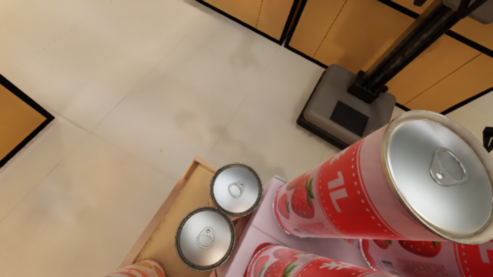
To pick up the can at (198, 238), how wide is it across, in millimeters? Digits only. 80
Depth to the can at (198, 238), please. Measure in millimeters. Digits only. 296
